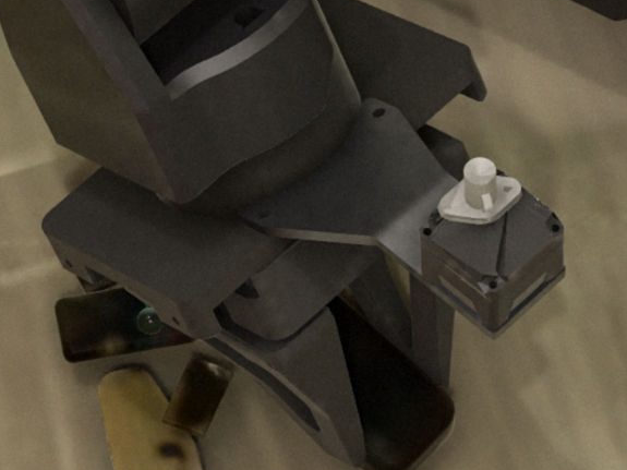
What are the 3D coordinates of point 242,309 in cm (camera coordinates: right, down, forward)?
(-1.7, 1.8, 99.8)

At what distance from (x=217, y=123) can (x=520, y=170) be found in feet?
0.60

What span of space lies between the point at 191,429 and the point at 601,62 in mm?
169

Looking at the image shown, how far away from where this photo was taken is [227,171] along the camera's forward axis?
986mm

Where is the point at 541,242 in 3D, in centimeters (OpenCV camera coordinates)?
(5.3, 0.2, 93.8)

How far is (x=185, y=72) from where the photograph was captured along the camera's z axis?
0.96m

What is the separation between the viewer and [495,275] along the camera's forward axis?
93.5 cm

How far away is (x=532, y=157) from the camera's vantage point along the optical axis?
1134 millimetres

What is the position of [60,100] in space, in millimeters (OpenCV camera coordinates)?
(-62, -33, 987)

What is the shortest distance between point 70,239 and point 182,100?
69 mm

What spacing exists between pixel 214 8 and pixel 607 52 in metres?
0.21

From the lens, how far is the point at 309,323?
100.1 centimetres

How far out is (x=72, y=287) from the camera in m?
1.11

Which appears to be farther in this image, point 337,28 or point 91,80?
point 337,28

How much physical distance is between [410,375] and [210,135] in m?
0.13

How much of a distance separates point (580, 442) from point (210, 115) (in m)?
0.18

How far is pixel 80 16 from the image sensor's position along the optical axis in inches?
37.13

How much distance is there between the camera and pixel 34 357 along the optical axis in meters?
1.10

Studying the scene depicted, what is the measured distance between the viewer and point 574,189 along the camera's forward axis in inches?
44.45
